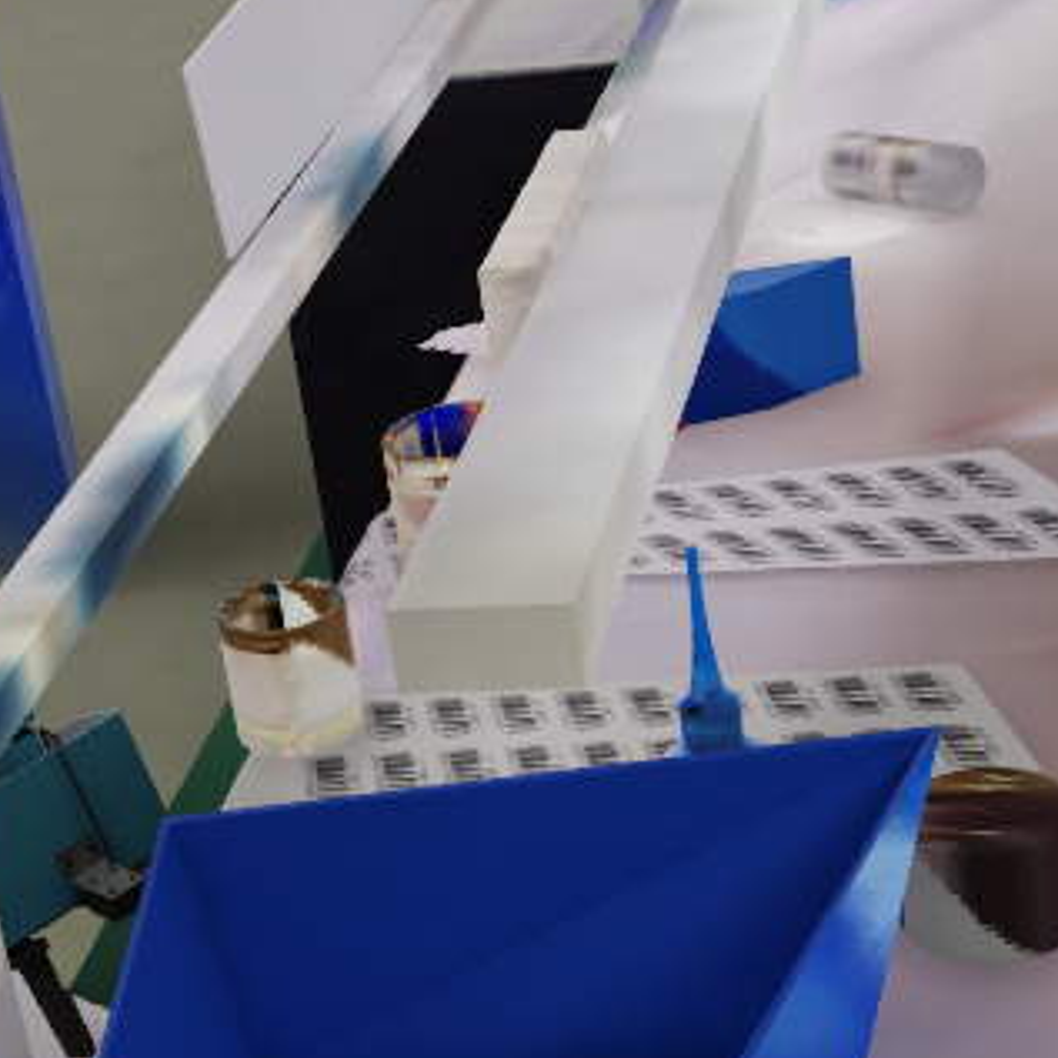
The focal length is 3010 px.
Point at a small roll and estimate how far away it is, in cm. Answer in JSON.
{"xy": [889, 181], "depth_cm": 181.9}
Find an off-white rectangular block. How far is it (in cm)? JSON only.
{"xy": [549, 221], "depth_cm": 119.9}
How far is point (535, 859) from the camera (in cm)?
106.4
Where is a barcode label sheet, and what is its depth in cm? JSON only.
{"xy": [896, 525], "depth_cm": 144.8}
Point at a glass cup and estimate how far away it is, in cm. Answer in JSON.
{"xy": [285, 649], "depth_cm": 131.9}
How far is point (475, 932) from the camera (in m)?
1.084
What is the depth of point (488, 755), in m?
1.315
